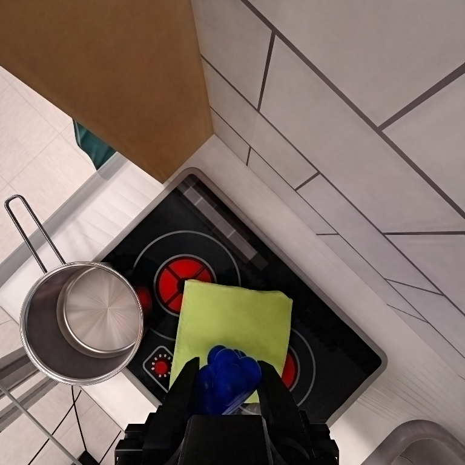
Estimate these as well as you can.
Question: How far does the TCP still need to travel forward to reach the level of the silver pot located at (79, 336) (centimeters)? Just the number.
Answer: 3.7

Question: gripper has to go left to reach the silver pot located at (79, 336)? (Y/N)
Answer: Y

